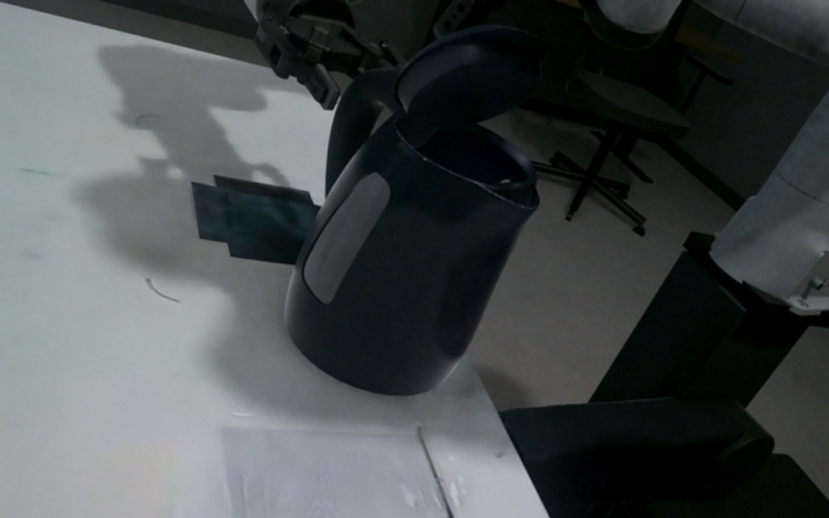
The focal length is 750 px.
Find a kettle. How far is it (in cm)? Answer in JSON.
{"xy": [365, 289], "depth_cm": 54.4}
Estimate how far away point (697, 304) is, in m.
1.063
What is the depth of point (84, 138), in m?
0.756
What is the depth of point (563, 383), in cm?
209.3
